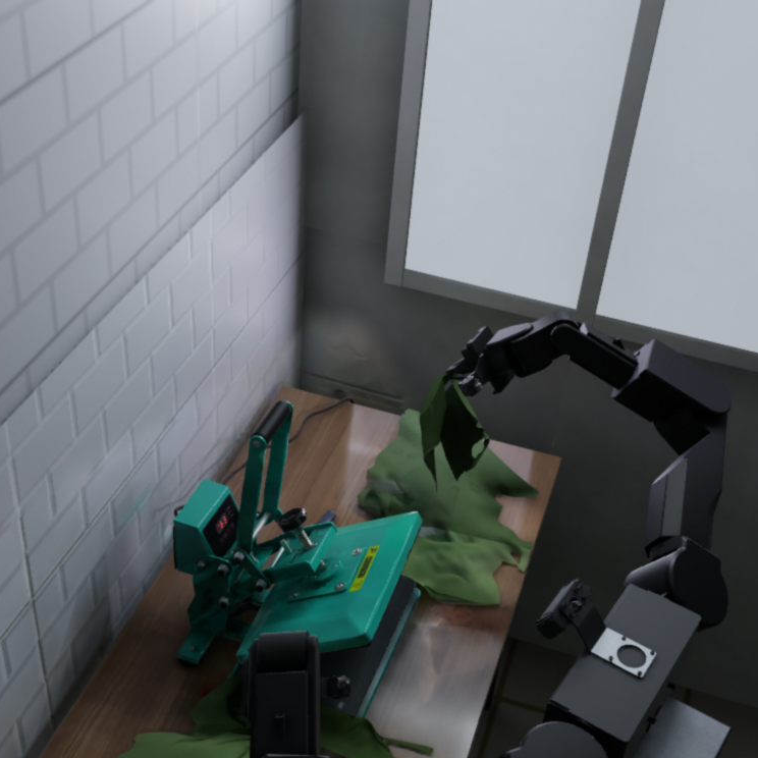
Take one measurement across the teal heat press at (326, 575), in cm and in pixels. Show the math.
Actual size ~ 44.1 cm
Edges: (181, 509), (411, 614)
Size in pixels = sqrt((411 - 181)**2 + (614 - 509)**2) = 253 px
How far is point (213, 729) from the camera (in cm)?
185.7
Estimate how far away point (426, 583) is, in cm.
213.8
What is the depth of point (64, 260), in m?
1.613
